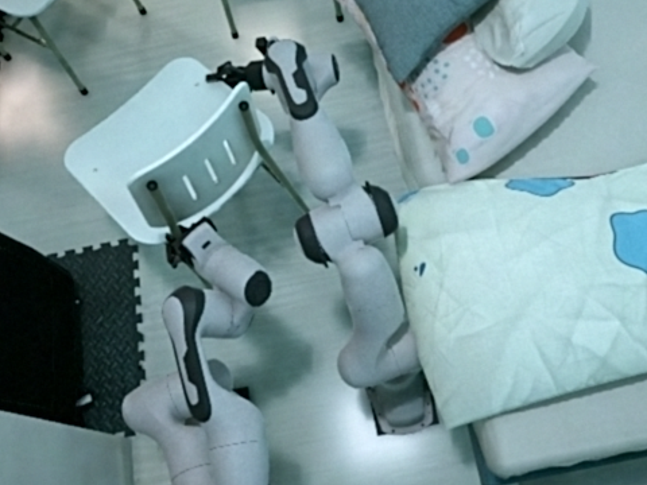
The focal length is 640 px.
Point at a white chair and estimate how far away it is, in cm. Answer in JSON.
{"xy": [179, 178], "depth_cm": 123.9}
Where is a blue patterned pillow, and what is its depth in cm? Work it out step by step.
Position in the image: (545, 282)
Opposite edges: (558, 177), (608, 381)
Size in the image = √((608 − 558)² + (381 − 177)²) = 210 px
Actual size ≈ 42.6 cm
Depth = focal length × actual size ÷ size in the image = 640 × 42.6 ÷ 210 = 129.8 cm
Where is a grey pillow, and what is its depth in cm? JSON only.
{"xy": [405, 24], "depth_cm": 136.2}
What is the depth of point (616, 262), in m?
1.218
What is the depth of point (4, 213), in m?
2.083
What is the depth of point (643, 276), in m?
1.209
